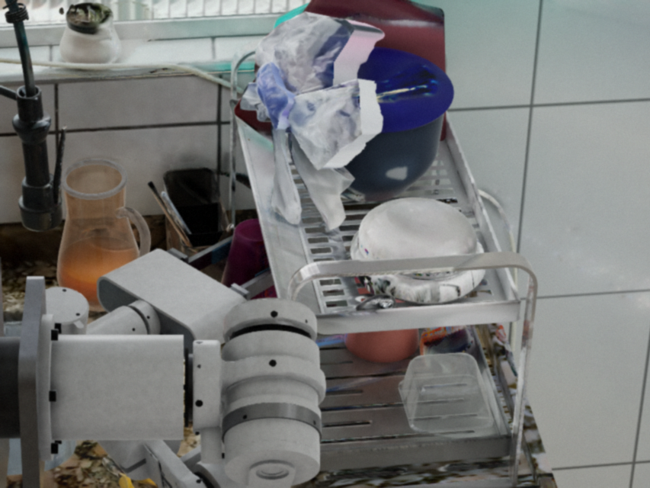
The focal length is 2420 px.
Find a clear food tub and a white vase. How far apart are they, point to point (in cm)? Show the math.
Clear food tub: at (437, 379), depth ≈ 278.8 cm
White vase: at (88, 43), depth ≈ 292.1 cm
Gap in the image plane ≈ 57.8 cm
Depth gap = 292.1 - 278.8 = 13.3 cm
Total distance = √(gap in the image plane² + depth gap²) = √(57.8² + 13.3²) = 59.3 cm
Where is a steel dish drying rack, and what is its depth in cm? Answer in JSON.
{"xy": [437, 447], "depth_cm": 272.4}
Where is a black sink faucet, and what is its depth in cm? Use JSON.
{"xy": [46, 185], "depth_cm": 274.6}
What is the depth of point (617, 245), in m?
3.246
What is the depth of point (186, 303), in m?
2.695
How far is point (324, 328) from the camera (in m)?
2.603
